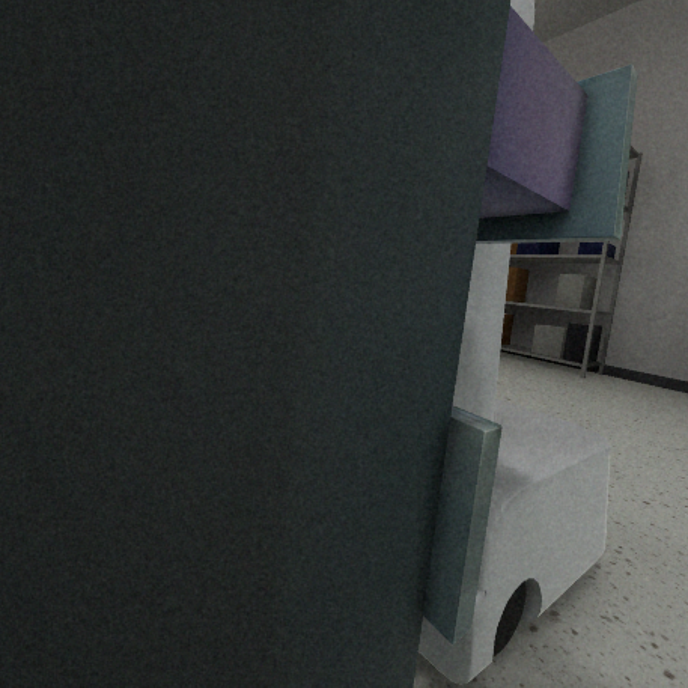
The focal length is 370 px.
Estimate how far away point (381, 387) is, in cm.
18.4
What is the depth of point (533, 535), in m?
0.551
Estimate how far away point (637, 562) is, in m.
0.821
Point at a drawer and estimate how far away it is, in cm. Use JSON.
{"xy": [480, 440], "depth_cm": 21.3}
